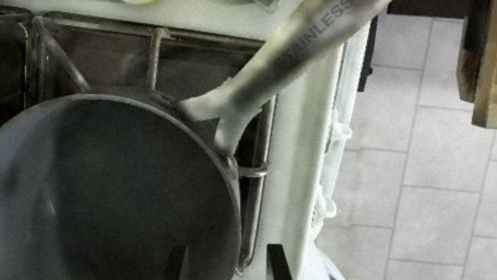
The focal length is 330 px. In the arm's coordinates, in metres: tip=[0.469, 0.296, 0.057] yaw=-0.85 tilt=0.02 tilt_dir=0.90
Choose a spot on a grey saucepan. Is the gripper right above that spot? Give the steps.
Grey saucepan: pixel (106, 224)
Going straight down, the gripper lands at: (229, 176)
Offset right in the image ~ -0.104 m
Offset up in the image ~ -0.047 m
Image right, in the arm's axes = (cos(yaw), sin(yaw)) = (cos(-0.85), sin(-0.85)) = (0.660, -0.751)
Image up, in the arm's axes = (-sin(yaw), cos(yaw)) = (0.751, 0.660)
Move = offset right * image right + offset up * image up = -0.104 * (0.660, -0.751) + (-0.047) * (0.751, 0.660) = (-0.104, 0.047) m
New position = tip + move = (0.469, 0.296) + (-0.104, 0.047) = (0.365, 0.343) m
Distance to move = sqrt((-0.104)**2 + 0.047**2) = 0.114 m
Lined up (within 0.02 m)? 0.114 >= 0.02, so no
